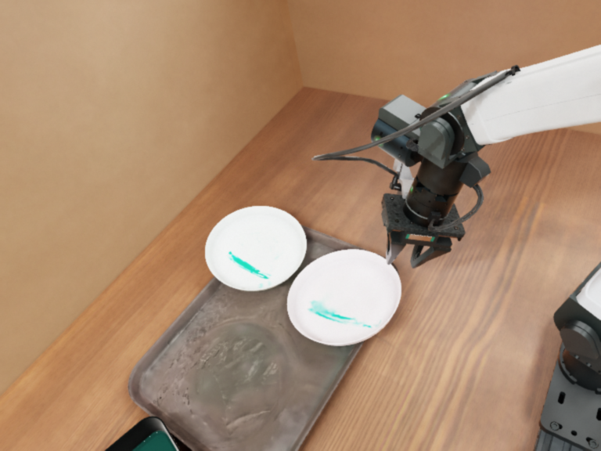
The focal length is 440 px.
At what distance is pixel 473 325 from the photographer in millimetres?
663

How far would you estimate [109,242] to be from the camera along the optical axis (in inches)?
32.63

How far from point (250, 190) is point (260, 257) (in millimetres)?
212

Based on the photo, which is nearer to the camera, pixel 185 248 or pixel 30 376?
pixel 30 376

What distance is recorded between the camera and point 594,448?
48.9cm

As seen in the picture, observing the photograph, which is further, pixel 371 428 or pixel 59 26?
pixel 59 26

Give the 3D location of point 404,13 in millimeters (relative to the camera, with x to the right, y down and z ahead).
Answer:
(220, -449, 935)

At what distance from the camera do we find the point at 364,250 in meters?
0.750

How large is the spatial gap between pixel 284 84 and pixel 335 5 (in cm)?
22.9

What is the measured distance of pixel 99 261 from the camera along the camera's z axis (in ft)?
2.695

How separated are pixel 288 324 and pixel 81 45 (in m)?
0.548

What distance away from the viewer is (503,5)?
825mm

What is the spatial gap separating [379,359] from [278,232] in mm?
306

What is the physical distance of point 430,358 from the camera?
0.641 meters

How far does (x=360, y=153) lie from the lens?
98.2cm

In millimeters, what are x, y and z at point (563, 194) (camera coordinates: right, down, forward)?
(475, -56, 799)

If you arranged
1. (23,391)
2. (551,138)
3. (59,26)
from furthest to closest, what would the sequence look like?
(551,138), (23,391), (59,26)

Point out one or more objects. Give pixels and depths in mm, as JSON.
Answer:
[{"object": "white plate", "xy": [366, 304], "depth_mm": 693}]
